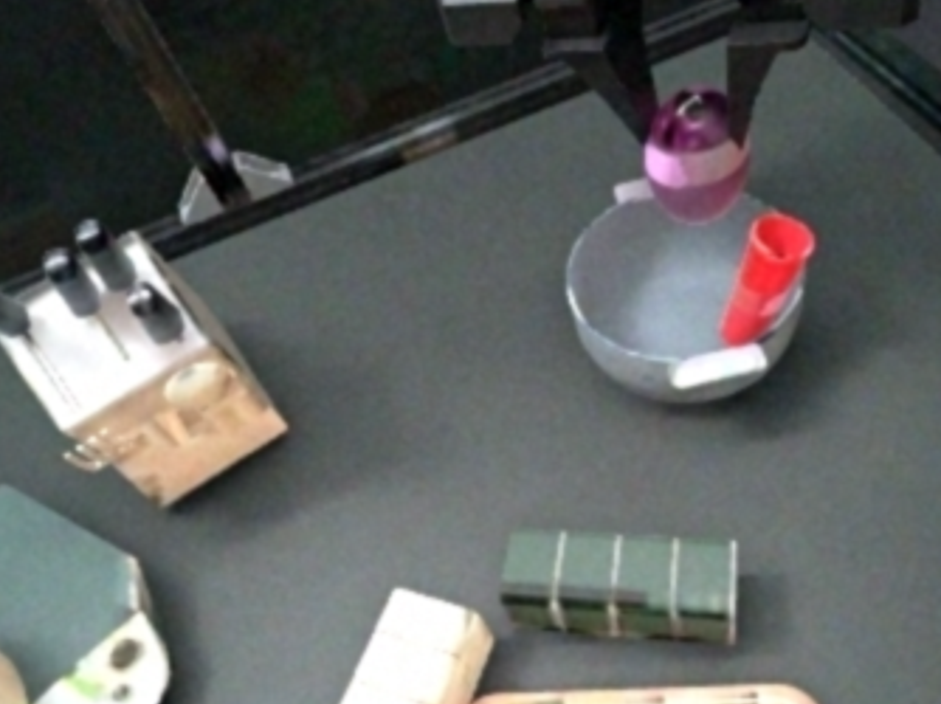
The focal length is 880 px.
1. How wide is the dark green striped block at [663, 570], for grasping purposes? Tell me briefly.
Close to 4.4 cm.
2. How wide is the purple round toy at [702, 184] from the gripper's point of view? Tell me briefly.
Looks like 4.6 cm.
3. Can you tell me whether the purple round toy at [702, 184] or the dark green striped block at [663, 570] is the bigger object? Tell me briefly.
I think the dark green striped block.
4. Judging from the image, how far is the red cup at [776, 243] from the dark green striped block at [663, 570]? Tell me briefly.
Around 16.6 cm, point to point.
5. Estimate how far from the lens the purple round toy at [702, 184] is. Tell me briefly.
39.5 cm.
